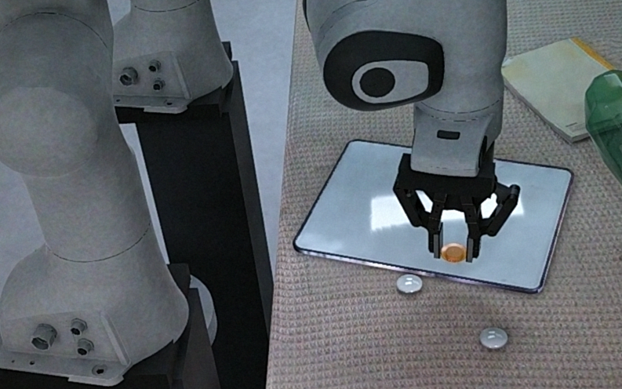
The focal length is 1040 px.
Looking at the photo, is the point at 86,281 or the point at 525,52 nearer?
the point at 86,281

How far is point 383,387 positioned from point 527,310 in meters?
0.188

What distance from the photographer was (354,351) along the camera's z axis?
1119 millimetres

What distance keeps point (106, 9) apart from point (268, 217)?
58.25 inches

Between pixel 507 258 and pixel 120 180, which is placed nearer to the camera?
pixel 120 180

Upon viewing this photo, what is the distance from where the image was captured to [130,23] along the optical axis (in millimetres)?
1462

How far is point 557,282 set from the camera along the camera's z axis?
1171mm

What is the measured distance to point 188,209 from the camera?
1620mm

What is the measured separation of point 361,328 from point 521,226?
243 millimetres

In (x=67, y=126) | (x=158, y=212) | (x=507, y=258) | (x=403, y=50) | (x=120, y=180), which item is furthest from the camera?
(x=158, y=212)

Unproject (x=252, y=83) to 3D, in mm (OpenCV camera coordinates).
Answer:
(-160, -306, 2885)

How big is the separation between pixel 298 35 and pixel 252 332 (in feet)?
1.693

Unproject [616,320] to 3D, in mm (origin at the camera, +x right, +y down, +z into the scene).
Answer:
(328, 135, 1119)

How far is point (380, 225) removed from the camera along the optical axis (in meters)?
1.269

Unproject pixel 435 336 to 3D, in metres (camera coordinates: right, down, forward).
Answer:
(0.135, 0.153, 1.126)

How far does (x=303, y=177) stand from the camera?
1.363 metres

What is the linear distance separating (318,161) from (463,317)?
0.341 meters

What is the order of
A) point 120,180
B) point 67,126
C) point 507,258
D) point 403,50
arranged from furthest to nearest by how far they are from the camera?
1. point 507,258
2. point 120,180
3. point 403,50
4. point 67,126

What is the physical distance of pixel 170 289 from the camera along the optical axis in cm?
112.5

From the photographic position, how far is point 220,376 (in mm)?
1867

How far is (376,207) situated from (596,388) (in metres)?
0.367

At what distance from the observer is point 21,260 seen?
1.150 meters

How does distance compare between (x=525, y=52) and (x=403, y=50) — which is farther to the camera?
(x=525, y=52)
